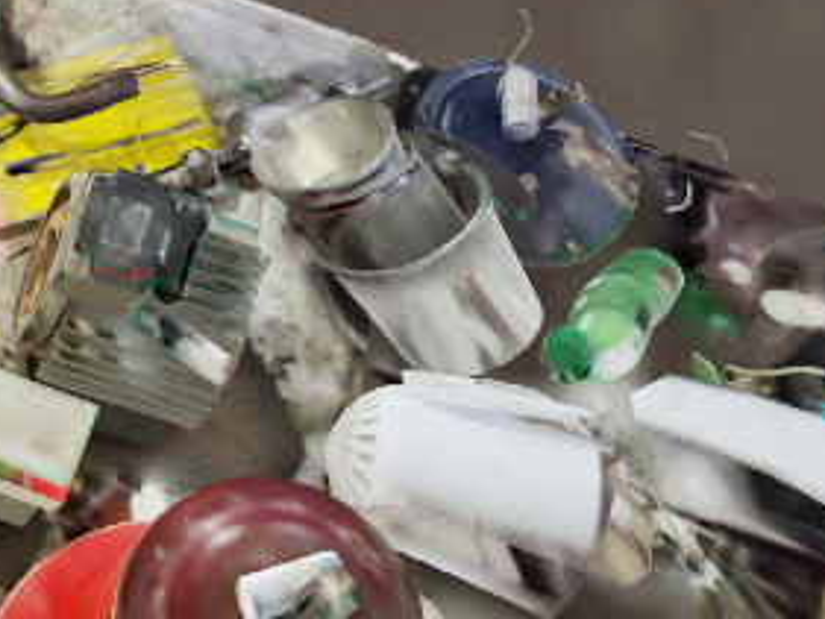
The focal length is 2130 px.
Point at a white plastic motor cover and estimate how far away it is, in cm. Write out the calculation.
Location: (535, 479)
Endpoints: (343, 410), (604, 530)
Apparent span = √((604 − 343)² + (530 − 410)²) = 287 px
True span ≈ 18.5 cm
Distance = focal length × true span ÷ apparent span = 2130 × 18.5 ÷ 287 = 137.3 cm
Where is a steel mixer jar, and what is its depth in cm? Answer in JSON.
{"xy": [386, 239], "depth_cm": 144.6}
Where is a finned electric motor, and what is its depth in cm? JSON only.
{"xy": [148, 303], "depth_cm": 130.7}
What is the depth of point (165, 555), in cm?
110.5
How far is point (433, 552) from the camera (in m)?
1.39
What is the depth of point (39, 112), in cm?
143.5
